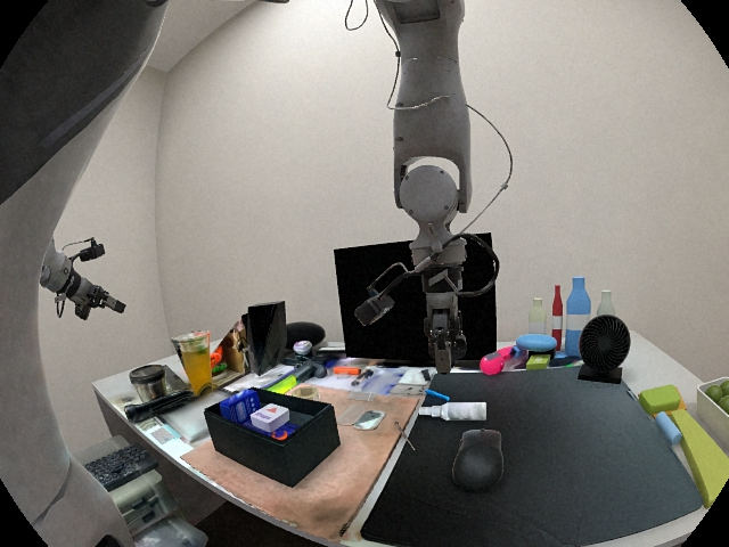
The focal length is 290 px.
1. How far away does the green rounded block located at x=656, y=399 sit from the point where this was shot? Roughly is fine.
Depth: 0.26 metres.
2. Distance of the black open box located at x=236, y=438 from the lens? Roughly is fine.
That's 0.33 metres.
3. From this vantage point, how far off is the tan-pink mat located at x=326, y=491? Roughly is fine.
About 0.29 metres.
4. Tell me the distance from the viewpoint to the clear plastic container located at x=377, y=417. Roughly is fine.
Somewhere near 0.46 metres.
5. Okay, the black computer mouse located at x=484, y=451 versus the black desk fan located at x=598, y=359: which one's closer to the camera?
The black computer mouse, it seems.
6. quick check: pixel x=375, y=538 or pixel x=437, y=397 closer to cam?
Pixel x=375, y=538 is nearer the lens.
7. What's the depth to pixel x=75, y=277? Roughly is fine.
Roughly 0.36 metres.
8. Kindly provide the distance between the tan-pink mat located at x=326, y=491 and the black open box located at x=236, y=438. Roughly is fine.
My estimate is 0.14 metres.
